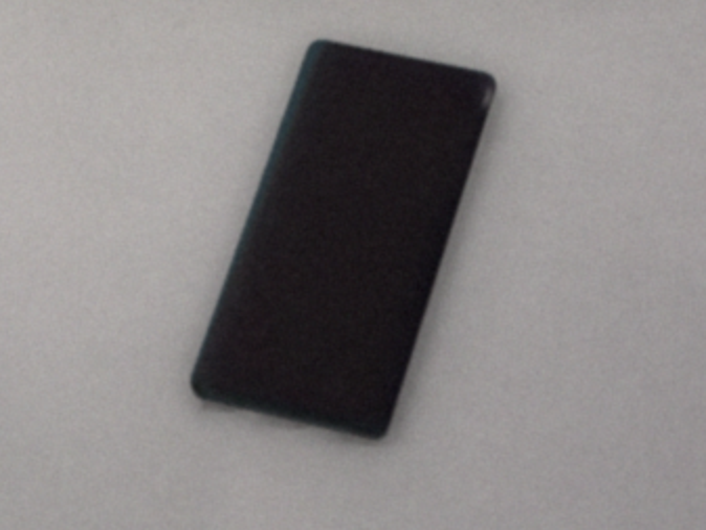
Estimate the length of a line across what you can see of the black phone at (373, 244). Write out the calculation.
True size ≈ 7.2 cm
Opposite edges: (251, 206), (441, 266)
Size in pixels = √((441 − 251)² + (266 − 206)²) = 199 px
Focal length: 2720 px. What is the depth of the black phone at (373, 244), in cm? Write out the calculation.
Distance from the camera = focal length × true size ÷ size in pixels = 2720 × 7.2 ÷ 199 = 98.4 cm
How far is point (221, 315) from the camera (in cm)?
95.7
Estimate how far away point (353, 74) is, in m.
1.000
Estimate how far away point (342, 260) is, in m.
0.962
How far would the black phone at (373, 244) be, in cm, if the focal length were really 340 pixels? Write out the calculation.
Distance from the camera = focal length × true size ÷ size in pixels = 340 × 7.2 ÷ 199 = 12.3 cm
